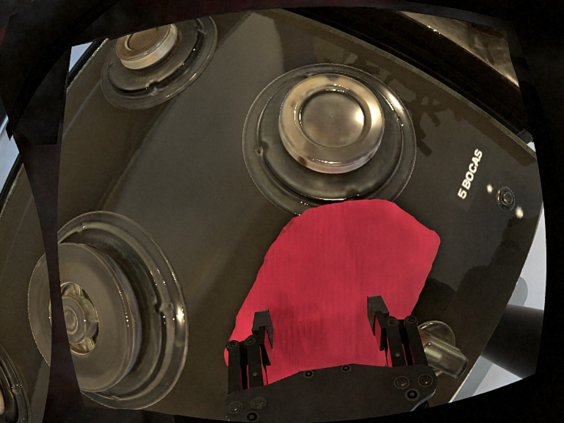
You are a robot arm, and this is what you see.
what is distance of the surface at (479, 244) to the camera
Tell me briefly.
The surface at (479, 244) sits about 21.1 cm away.
Work out how far the surface at (479, 163) is from the camera's viewpoint. Tell me briefly.
Estimated at 22.2 cm.
How far away from the viewer does the surface at (504, 136) sit? Tell me briefly.
That's 22.3 cm.
Which of the surface at (439, 98) and the surface at (482, 330) is the camera farther from? Tell me briefly.
The surface at (439, 98).
The surface at (81, 96) further away than the surface at (415, 176)? True or false?
true
